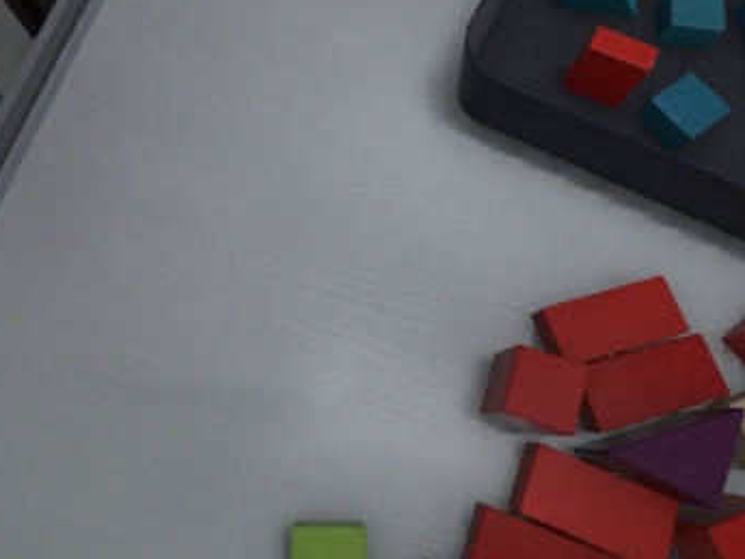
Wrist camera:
> Could a parallel gripper set to 60 millimeters close around the red plank near (560, 482)?
(A) Yes
(B) No
A
> In this picture, how far from the camera is the red plank near (560, 482)?
(A) 93 millimeters
(B) 415 millimeters
(C) 196 millimeters
(D) 879 millimeters
C
